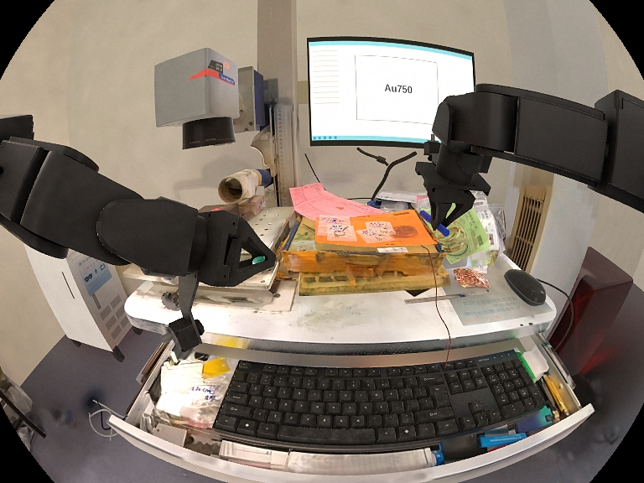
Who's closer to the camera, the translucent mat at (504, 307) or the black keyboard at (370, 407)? black keyboard
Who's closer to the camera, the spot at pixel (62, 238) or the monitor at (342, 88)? spot at pixel (62, 238)
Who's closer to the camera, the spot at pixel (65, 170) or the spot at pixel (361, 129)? spot at pixel (65, 170)
